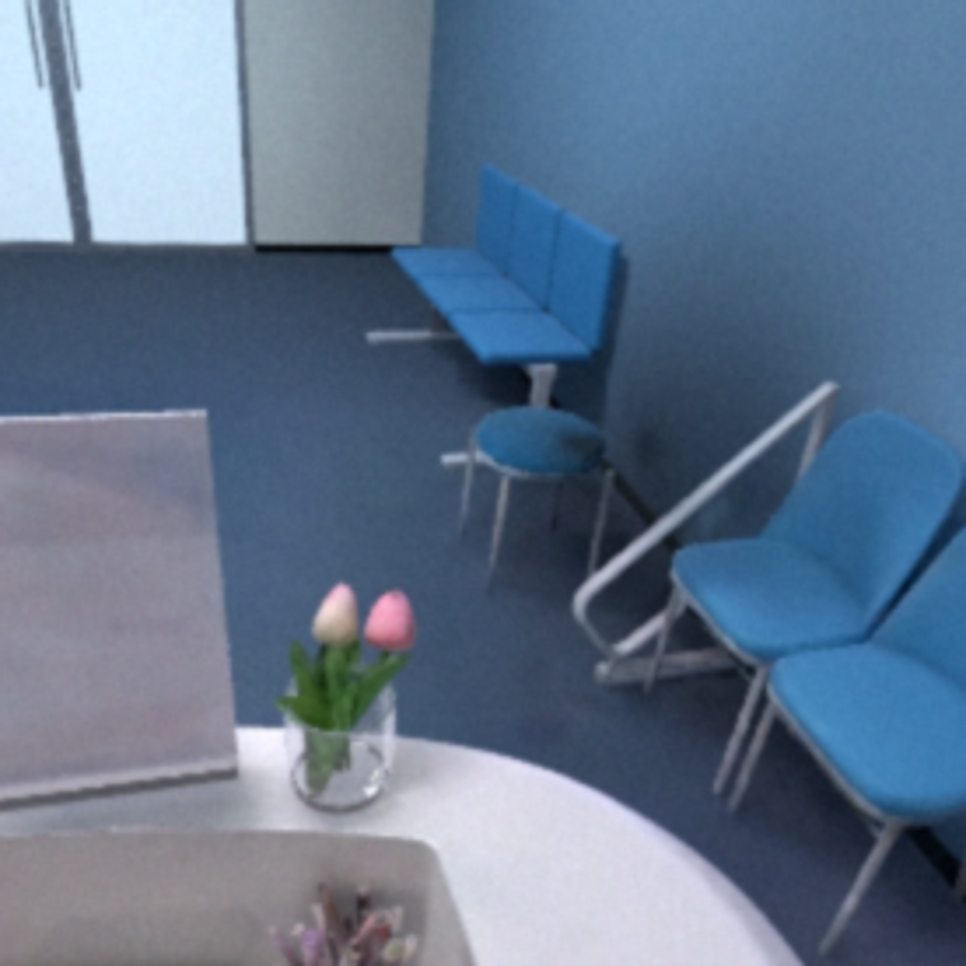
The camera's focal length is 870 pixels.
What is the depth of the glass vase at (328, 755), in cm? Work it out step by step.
Actual size ≈ 7.8 cm
Edge pixels: (287, 762), (395, 744)
Apparent size = sqrt((395 - 287)^2 + (762 - 744)^2) = 109 px
Distance = focal length * actual size / apparent size = 870 * 7.8 / 109 = 62.3 cm
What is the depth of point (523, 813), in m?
0.666
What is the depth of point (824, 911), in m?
1.746
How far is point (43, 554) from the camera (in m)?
0.530
